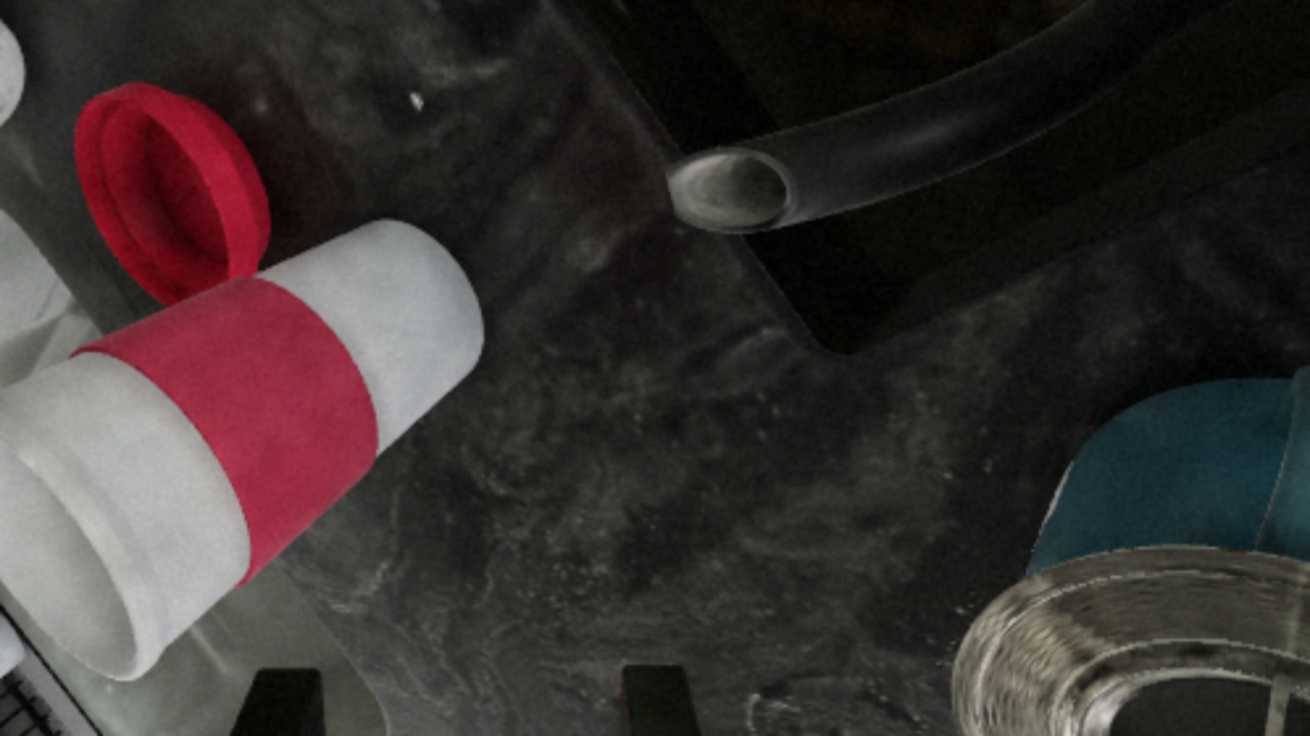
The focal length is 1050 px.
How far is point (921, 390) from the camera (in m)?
0.284
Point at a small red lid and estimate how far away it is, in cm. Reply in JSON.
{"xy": [148, 172], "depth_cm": 45.4}
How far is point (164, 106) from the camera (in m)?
0.390
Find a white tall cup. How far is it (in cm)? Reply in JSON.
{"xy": [117, 471], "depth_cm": 26.6}
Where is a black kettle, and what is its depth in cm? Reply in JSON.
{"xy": [724, 177], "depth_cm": 12.7}
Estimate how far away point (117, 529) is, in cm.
26.0
